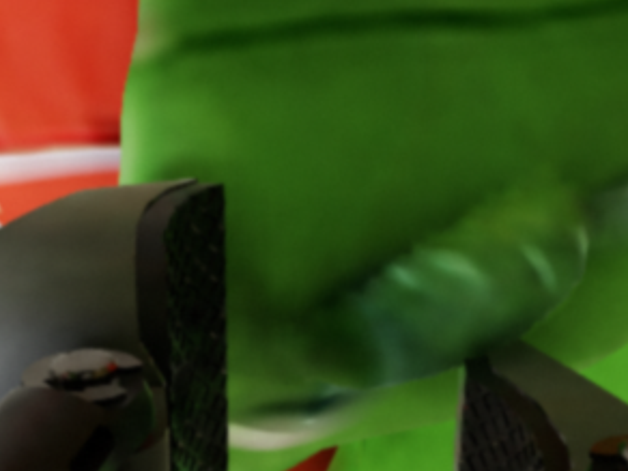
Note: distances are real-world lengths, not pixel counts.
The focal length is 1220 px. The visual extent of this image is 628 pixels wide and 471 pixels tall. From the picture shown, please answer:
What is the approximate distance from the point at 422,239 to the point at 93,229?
0.046 metres

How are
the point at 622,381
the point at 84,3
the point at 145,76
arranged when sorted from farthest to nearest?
the point at 622,381 > the point at 84,3 > the point at 145,76

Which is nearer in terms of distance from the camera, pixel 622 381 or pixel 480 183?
pixel 480 183

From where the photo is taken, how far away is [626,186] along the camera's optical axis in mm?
136

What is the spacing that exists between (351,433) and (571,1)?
6.3cm

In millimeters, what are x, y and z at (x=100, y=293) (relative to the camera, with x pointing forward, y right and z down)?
(97, -17, 5)

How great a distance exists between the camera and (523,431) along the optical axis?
0.115m

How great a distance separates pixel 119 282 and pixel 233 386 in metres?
0.056

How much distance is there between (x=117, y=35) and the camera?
0.180 metres

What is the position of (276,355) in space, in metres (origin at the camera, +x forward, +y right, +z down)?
(0.141, -0.004, 0.014)

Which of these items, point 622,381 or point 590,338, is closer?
point 590,338

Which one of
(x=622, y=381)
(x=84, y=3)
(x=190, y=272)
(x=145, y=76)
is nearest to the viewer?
(x=190, y=272)

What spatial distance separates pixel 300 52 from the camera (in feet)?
0.449

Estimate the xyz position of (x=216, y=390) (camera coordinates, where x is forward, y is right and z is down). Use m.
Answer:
(0.120, -0.010, 0.015)

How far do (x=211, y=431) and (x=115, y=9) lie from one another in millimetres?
82

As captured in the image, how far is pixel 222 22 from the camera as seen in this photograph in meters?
0.136

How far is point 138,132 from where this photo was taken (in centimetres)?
13.6

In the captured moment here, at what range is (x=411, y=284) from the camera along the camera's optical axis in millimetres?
129

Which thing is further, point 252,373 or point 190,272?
point 252,373

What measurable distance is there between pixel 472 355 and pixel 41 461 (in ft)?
0.203

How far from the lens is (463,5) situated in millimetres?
139

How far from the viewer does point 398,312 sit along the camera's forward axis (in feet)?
0.419
